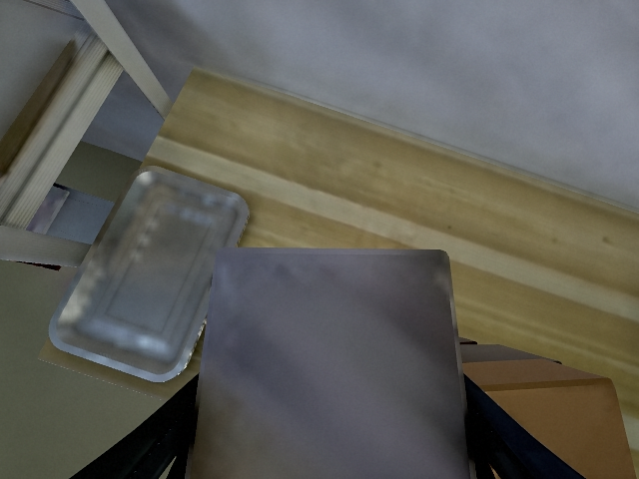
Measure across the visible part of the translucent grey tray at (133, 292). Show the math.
Real span ≈ 30.7 cm
Edges: (108, 366), (187, 176)
Span in the image = √((187 − 108)² + (366 − 176)²) = 206 px
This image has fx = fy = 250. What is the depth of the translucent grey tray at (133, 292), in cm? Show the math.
Depth = focal length × real span ÷ span in the image = 250 × 30.7 ÷ 206 = 37.3 cm
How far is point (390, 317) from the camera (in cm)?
7.1
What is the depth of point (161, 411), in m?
0.066
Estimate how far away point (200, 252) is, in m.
0.410
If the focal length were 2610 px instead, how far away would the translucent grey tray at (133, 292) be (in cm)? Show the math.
Depth = focal length × real span ÷ span in the image = 2610 × 30.7 ÷ 206 = 389.0 cm
